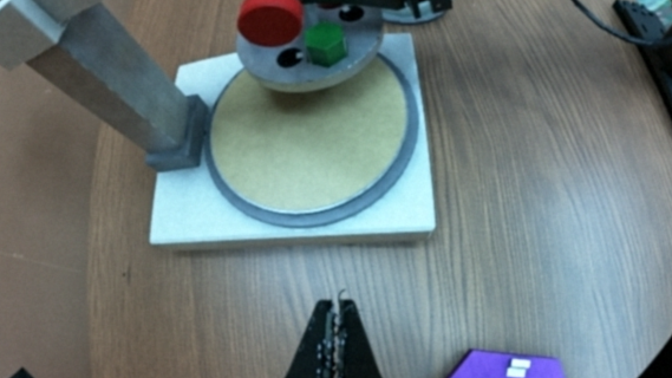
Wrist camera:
Need the left-right offset of the machine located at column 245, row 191 wrt the fingertips.
Laterally, the machine lies away from the gripper tips by 7.6 centimeters to the left.
How far off is point column 311, row 47 from the hand's fingertips?
Point column 311, row 47 lies roughly 18.1 centimeters from the fingertips.
I need to center on point column 494, row 299. Shift left or right?
Point column 494, row 299 lies to the gripper's right.
20 centimeters forward along the gripper axis — would that still leave it short of the machine? (Y/N)
N.
